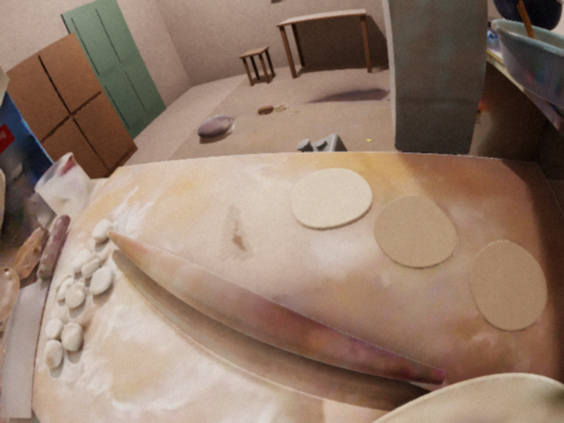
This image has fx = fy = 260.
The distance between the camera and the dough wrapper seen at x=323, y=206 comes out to 9.0 inches.
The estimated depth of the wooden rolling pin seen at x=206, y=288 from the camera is 6.5 inches.
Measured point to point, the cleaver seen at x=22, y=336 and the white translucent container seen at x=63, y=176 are 11.5 inches apart.
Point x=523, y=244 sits 5.8 inches from the camera.
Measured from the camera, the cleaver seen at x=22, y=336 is 7.8 inches away.
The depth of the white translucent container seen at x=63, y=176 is 14.1 inches.
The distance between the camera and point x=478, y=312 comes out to 5.1 inches.
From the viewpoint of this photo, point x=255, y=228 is 9.2 inches away.
